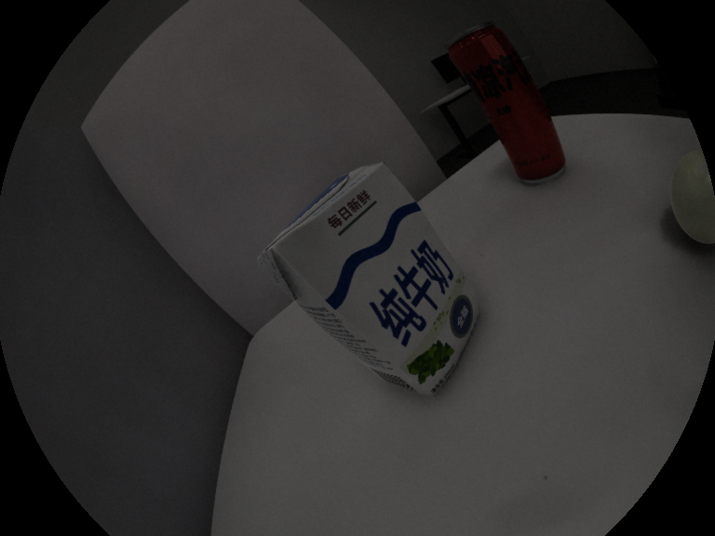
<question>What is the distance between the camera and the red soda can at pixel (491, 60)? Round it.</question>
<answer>13 centimetres</answer>
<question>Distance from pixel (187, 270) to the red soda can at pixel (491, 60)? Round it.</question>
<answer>44 centimetres</answer>
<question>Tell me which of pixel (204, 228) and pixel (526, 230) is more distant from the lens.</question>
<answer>pixel (204, 228)</answer>
